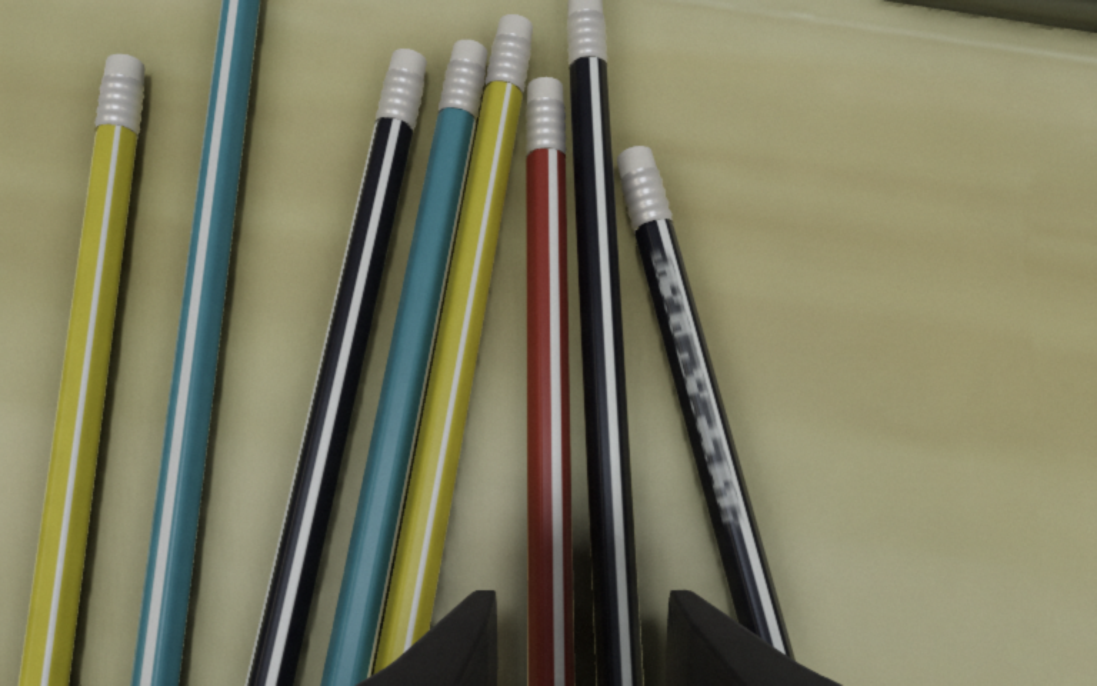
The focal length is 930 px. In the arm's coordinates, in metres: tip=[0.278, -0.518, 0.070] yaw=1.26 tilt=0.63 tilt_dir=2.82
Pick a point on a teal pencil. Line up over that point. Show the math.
Teal pencil: at (376, 522)
Going straight down, the gripper lands at: (574, 633)
Error right in the picture ≈ -0.032 m
Error up in the picture ≈ 0.017 m
Picture right, in the arm's axes = (cos(yaw), sin(yaw)) = (cos(1.26), sin(1.26)) = (0.306, 0.952)
Picture up, in the arm's axes = (-sin(yaw), cos(yaw)) = (-0.952, 0.306)
Move = error right · picture right + error up · picture up = -0.032 · (0.306, 0.952) + 0.017 · (-0.952, 0.306) = (-0.026, -0.025) m
Target = tip + move = (0.278, -0.518) + (-0.026, -0.025) = (0.252, -0.543) m
Length of the move = √((-0.026)² + (-0.025)²) = 0.036 m
Lined up before moving (within 0.02 m)? 0.036 ≥ 0.02, so no
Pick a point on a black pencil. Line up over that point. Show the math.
Black pencil: at (612, 553)
Going straight down, the gripper lands at: (574, 633)
Error right in the picture ≈ 0.006 m
Error up in the picture ≈ 0.012 m
Picture right, in the arm's axes = (cos(yaw), sin(yaw)) = (cos(1.26), sin(1.26)) = (0.306, 0.952)
Picture up, in the arm's axes = (-sin(yaw), cos(yaw)) = (-0.952, 0.306)
Move = error right · picture right + error up · picture up = 0.006 · (0.306, 0.952) + 0.012 · (-0.952, 0.306) = (-0.010, 0.009) m
Target = tip + move = (0.278, -0.518) + (-0.010, 0.009) = (0.268, -0.509) m
Length of the move = √((-0.010)² + 0.009²) = 0.013 m
Lined up before moving (within 0.02 m)? 0.013 < 0.02, so yes
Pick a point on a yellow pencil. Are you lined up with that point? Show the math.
Yellow pencil: at (79, 479)
Going straight down, the gripper lands at: (574, 633)
Error right in the picture ≈ -0.079 m
Error up in the picture ≈ 0.023 m
Picture right, in the arm's axes = (cos(yaw), sin(yaw)) = (cos(1.26), sin(1.26)) = (0.306, 0.952)
Picture up, in the arm's axes = (-sin(yaw), cos(yaw)) = (-0.952, 0.306)
Move = error right · picture right + error up · picture up = -0.079 · (0.306, 0.952) + 0.023 · (-0.952, 0.306) = (-0.046, -0.068) m
Target = tip + move = (0.278, -0.518) + (-0.046, -0.068) = (0.232, -0.586) m
Length of the move = √((-0.046)² + (-0.068)²) = 0.082 m
Lined up (within 0.02 m)? 0.082 ≥ 0.02, so no
